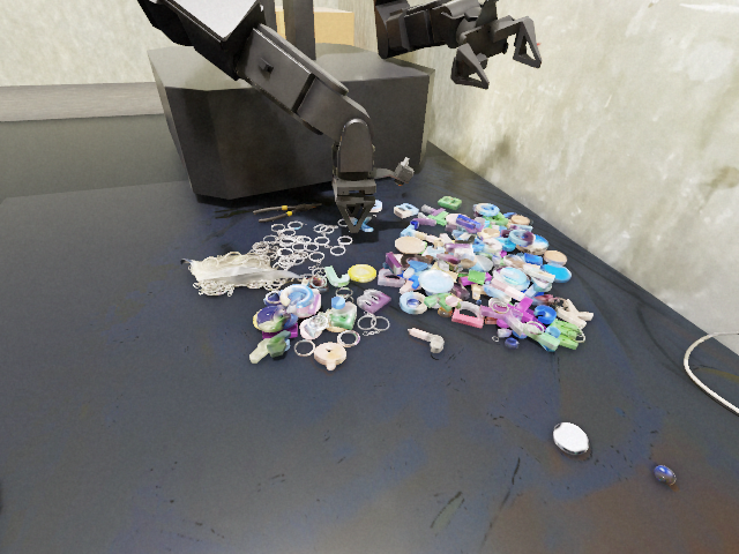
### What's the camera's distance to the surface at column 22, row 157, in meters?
The surface at column 22, row 157 is at a depth of 1.002 m.

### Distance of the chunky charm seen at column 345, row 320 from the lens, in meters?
The distance between the lens and the chunky charm seen at column 345, row 320 is 0.529 m.

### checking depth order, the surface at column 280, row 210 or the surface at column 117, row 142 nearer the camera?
In the comparison between the surface at column 280, row 210 and the surface at column 117, row 142, the closer to the camera is the surface at column 280, row 210.

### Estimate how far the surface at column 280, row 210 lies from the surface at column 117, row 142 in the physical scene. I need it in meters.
The actual distance between the surface at column 117, row 142 and the surface at column 280, row 210 is close to 0.684 m.

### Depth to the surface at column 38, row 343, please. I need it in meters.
The picture puts the surface at column 38, row 343 at a depth of 0.499 m.

